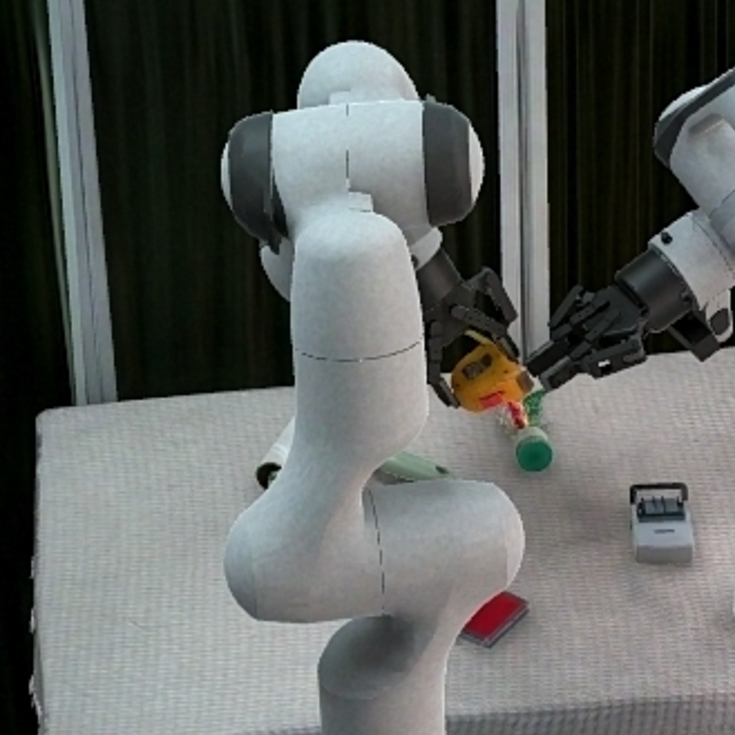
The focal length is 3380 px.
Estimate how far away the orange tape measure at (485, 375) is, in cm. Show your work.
True span ≈ 6.8 cm
Endpoints: (460, 405), (504, 355)
Span in pixels = sqrt((504 - 460)^2 + (405 - 355)^2) = 67 px
Distance = focal length * true span / span in pixels = 3380 * 6.8 / 67 = 343.0 cm
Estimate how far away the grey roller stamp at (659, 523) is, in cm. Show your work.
True span ≈ 6.1 cm
Endpoints: (630, 527), (689, 520)
Span in pixels = sqrt((689 - 630)^2 + (527 - 520)^2) = 59 px
Distance = focal length * true span / span in pixels = 3380 * 6.1 / 59 = 349.5 cm
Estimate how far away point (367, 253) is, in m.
2.756
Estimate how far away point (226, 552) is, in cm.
286.5
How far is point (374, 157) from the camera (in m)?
2.804
